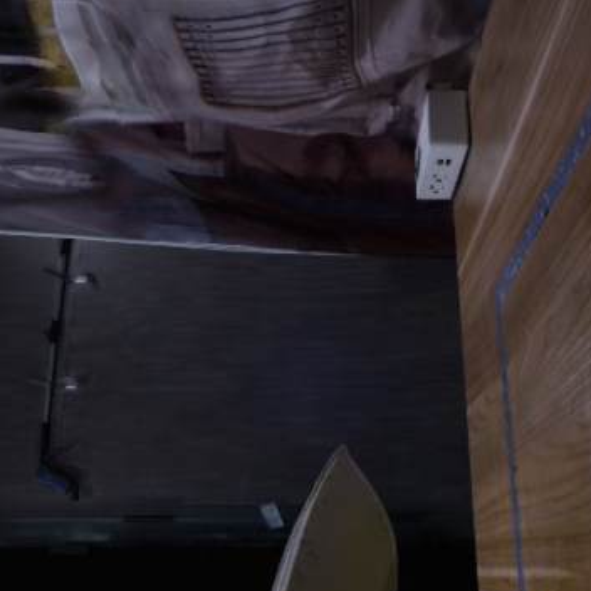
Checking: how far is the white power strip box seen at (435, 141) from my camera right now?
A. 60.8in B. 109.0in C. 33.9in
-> C
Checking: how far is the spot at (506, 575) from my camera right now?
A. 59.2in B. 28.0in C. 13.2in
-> B
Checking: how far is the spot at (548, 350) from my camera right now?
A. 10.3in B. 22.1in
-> B
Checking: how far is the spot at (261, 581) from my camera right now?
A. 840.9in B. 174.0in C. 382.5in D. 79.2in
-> D
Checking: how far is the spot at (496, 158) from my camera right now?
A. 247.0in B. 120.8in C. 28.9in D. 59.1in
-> C
